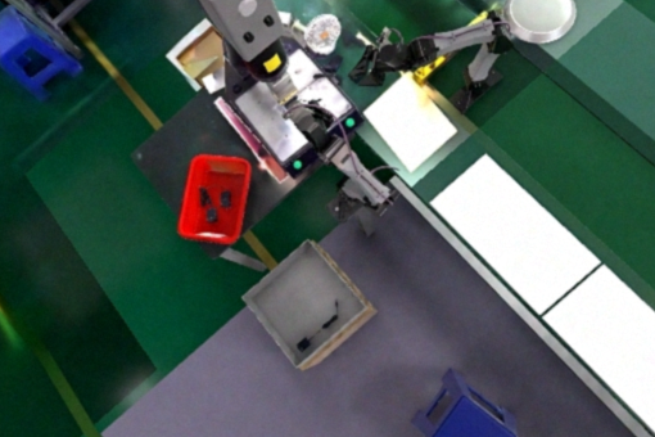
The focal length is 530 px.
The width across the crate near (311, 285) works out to 0.39 m.
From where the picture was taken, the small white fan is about 2.09 m away.
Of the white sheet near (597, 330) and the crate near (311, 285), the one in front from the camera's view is the white sheet.
